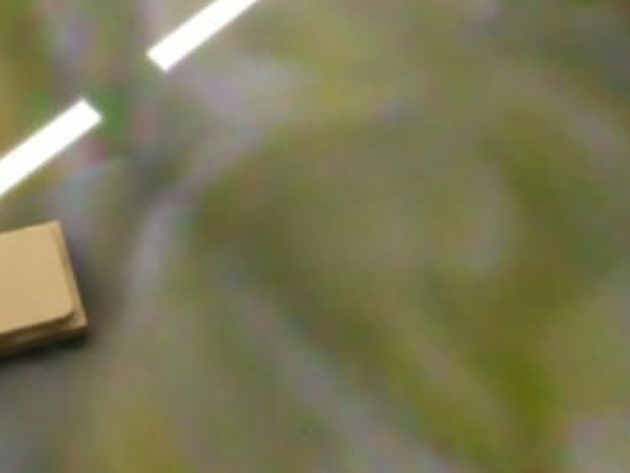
closer to viewer the point at (140, 9) vs the tan toy block located at (11, 293)	the tan toy block located at (11, 293)
sensor-to-point at (196, 393) distance	10.3 centimeters
distant one of the point at (291, 34), the point at (86, 204)	the point at (291, 34)
the point at (466, 409) depth	11.1 centimeters
distance from camera to the point at (454, 261)	12.1 centimeters
